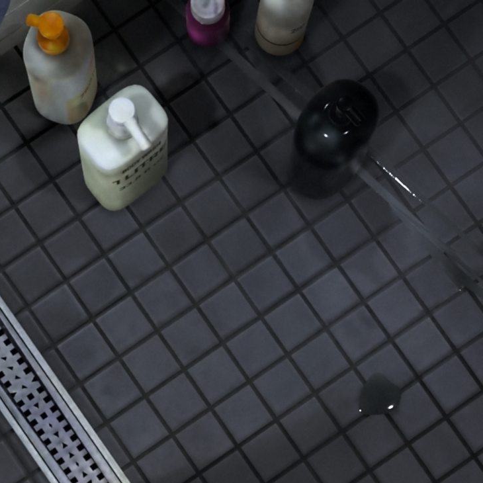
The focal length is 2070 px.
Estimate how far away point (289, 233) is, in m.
2.26
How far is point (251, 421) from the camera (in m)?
2.23
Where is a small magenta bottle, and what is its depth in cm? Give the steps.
Position in the image: (203, 16)
Opposite edges: (186, 23), (229, 23)
Span in pixels = 229 − 186 = 43 px
Physical span ≈ 4.7 cm
Depth = focal length × physical span ÷ span in pixels = 2070 × 4.7 ÷ 43 = 226.3 cm
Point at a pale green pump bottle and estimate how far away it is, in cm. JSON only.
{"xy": [113, 175], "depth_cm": 206.9}
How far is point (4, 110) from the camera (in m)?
2.29
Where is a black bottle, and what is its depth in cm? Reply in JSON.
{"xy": [338, 130], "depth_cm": 207.3}
